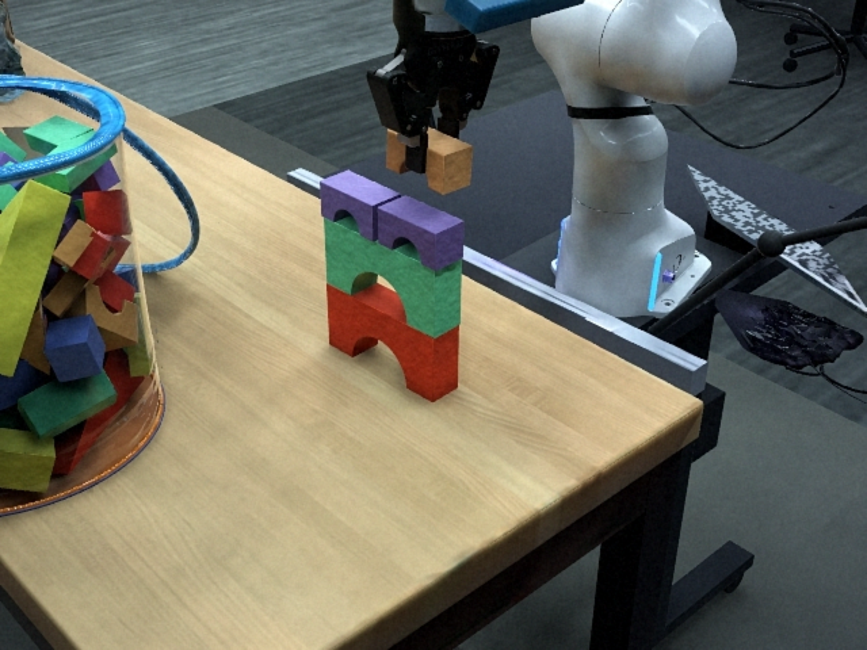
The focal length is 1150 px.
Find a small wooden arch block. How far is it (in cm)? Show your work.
Location: (442, 160)
Opposite edges: (447, 193), (450, 137)
Span in the image = √((450 - 447)² + (193 - 137)²) = 56 px
Physical span ≈ 5.2 cm
Distance from the camera = focal length × physical span / span in the image = 1150 × 5.2 / 56 = 106.8 cm
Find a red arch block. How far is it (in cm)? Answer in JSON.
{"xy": [420, 367], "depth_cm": 109.7}
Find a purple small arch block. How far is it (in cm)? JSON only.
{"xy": [348, 199], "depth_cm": 107.2}
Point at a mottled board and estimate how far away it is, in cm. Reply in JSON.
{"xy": [721, 198], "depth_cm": 159.5}
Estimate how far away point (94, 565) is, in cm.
91.7
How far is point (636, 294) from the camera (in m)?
1.417
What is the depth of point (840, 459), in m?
2.623
